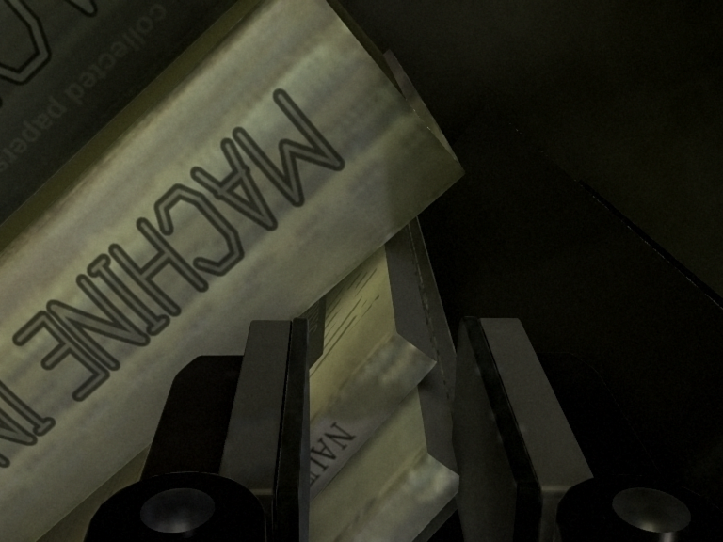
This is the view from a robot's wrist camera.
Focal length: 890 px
Measured from the camera, the closer of the point at column 573, row 118 and the point at column 312, row 503 is the point at column 312, row 503.
Of the point at column 516, row 538 and the point at column 322, row 454, the one farther from the camera is the point at column 322, row 454.
The nearer to the camera, of the point at column 666, row 193 and the point at column 217, row 146, is the point at column 217, row 146.
Relative to the camera, the point at column 244, row 70 sits at a depth of 132mm.
